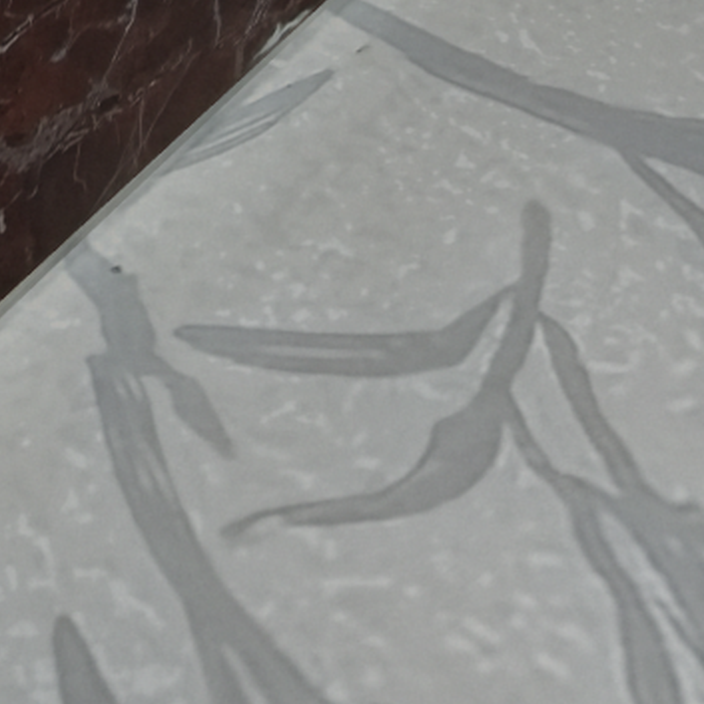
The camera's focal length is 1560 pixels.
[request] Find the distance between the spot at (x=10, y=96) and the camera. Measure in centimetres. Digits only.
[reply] 52.5
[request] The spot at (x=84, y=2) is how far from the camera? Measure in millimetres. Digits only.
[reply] 537
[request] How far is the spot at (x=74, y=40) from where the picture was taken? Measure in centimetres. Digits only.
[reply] 54.3
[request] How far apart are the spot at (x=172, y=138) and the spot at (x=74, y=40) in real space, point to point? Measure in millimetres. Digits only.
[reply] 98
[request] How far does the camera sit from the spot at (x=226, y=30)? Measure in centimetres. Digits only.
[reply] 63.2
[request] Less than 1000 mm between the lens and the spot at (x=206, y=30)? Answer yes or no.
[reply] yes
